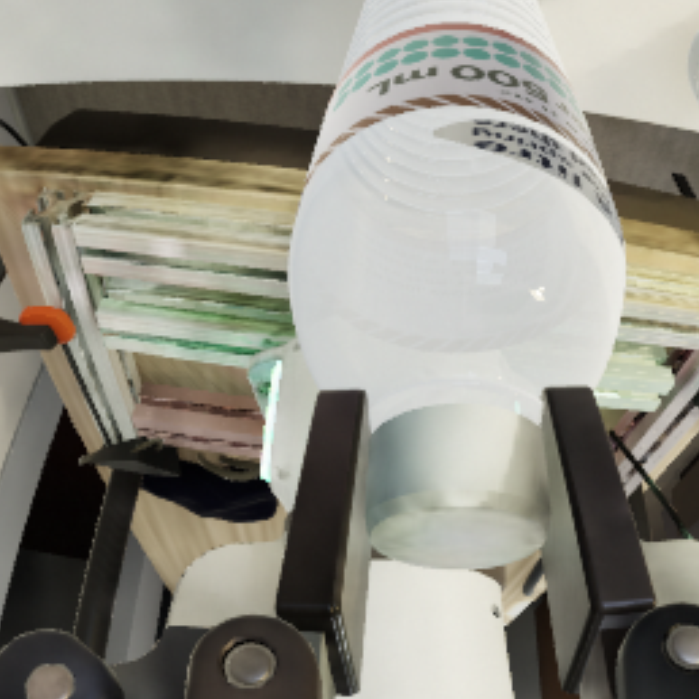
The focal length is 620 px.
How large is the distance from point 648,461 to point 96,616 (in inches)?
19.68

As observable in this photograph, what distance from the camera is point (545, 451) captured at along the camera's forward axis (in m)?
0.081

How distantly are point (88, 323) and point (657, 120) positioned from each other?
1.219 ft

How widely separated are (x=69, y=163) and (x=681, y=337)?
1.369ft

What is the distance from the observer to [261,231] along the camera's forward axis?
369 millimetres

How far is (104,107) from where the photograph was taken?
107.9 centimetres

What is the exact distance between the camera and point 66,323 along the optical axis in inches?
15.75

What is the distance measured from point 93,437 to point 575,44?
22.52 inches

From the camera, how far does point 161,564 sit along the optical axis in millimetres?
909

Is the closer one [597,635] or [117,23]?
[597,635]

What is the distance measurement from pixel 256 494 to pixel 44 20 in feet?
1.560

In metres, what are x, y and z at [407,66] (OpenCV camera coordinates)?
(0.010, -0.053, 0.109)

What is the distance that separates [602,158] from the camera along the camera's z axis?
1.077m

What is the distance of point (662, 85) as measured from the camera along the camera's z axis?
0.757ft

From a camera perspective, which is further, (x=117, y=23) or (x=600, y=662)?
(x=117, y=23)

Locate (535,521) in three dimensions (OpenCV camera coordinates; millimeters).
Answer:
(23, 22, 75)

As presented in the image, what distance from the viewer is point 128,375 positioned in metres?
0.493

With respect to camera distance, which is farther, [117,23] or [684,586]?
[117,23]

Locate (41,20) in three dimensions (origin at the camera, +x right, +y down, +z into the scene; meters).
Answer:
(-0.143, -0.143, 0.230)

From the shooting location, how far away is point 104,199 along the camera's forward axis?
36.3cm

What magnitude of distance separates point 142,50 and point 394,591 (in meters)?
0.260
